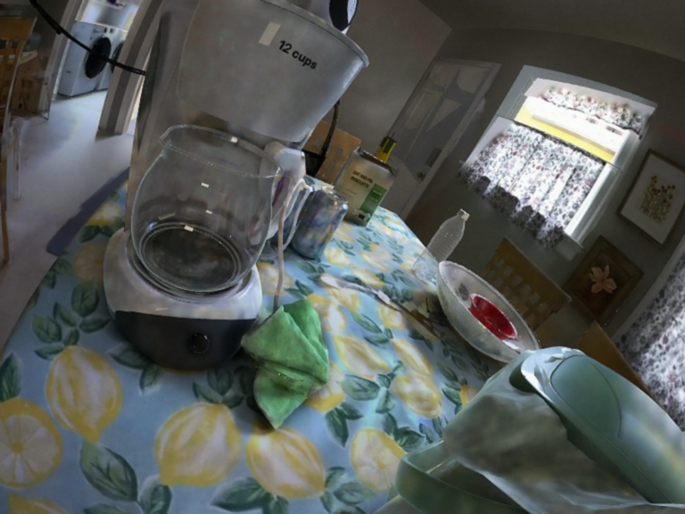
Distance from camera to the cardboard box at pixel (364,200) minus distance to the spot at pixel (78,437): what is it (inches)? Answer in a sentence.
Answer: Depth-wise, the cardboard box at pixel (364,200) exceeds the spot at pixel (78,437) by 27.1 inches.
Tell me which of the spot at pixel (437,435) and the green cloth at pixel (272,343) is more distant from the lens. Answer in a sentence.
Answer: In terms of distance to the camera, between the spot at pixel (437,435) and the green cloth at pixel (272,343) the larger belongs to the spot at pixel (437,435).
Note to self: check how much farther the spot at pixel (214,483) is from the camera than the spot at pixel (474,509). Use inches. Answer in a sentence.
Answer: The depth of the spot at pixel (214,483) exceeds that of the spot at pixel (474,509) by 3.4 inches.
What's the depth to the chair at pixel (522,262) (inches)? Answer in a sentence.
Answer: From the viewpoint of this photo, the chair at pixel (522,262) is 44.1 inches away.
